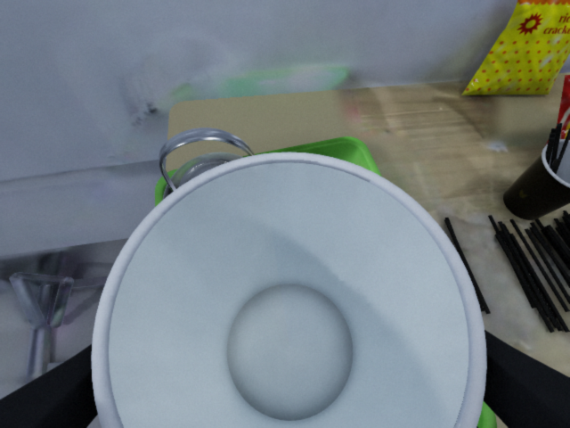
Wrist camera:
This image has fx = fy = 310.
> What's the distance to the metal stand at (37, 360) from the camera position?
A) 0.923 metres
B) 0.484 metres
A) 0.923 metres
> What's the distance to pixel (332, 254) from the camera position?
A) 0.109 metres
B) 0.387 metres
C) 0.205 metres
A) 0.109 metres
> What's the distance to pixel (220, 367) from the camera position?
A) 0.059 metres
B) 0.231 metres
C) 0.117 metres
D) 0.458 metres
C) 0.117 metres
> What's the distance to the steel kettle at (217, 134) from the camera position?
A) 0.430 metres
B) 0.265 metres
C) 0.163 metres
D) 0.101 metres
B) 0.265 metres
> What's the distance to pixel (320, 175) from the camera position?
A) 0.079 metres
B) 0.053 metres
A) 0.079 metres
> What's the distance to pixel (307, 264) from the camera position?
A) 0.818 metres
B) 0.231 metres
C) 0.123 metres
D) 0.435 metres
C) 0.123 metres
